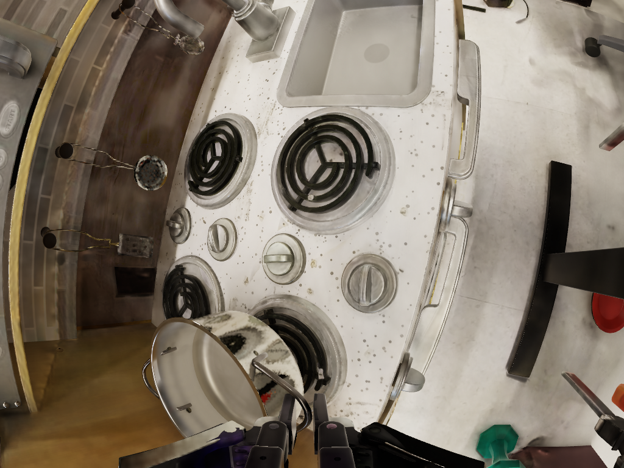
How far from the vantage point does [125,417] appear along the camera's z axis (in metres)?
0.188

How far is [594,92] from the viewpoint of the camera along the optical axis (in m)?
0.489

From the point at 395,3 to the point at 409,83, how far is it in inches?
6.31

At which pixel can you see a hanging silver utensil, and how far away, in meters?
(136, 177), 0.299 meters

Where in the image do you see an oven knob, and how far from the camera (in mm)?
(414, 377), 262 mm

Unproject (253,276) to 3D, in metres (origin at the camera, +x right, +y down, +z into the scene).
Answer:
(-0.066, 0.048, 0.310)

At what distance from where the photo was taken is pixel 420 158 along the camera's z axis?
235mm

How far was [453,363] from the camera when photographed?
0.673m

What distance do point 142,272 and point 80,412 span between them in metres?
0.253

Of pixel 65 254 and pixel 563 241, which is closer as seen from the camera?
pixel 65 254

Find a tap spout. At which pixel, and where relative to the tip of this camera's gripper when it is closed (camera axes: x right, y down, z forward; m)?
(191, 28), offset (-0.120, -0.317, 0.071)

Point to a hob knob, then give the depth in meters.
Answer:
(363, 278), 0.230 meters

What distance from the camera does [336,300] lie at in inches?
10.30

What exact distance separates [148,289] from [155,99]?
29.8 centimetres

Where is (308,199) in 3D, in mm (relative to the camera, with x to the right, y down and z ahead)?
(-4, -33, 265)

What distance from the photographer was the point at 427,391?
0.696 m

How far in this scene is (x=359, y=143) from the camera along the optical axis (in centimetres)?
25.8

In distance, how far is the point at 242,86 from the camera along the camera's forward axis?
1.161ft

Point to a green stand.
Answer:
[490,446]

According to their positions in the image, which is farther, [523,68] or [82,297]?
[523,68]

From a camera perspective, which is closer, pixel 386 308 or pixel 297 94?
pixel 386 308

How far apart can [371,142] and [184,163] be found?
11.70 inches
